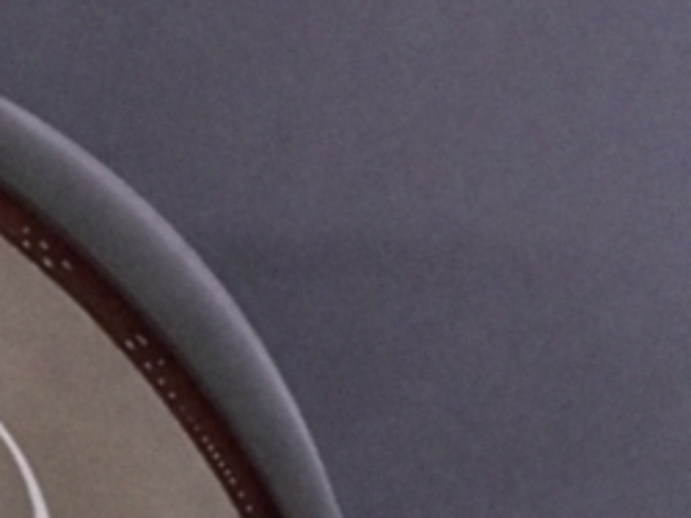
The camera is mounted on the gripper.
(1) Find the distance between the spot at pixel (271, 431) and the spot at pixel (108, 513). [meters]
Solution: 0.054 m
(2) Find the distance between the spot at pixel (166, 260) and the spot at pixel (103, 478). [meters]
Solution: 0.051 m
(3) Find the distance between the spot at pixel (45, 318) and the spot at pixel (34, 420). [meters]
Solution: 0.012 m
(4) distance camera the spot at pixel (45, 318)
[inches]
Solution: 5.3 in
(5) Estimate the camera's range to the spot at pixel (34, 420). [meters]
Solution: 0.143 m
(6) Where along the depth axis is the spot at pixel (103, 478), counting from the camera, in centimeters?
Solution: 14.2 cm
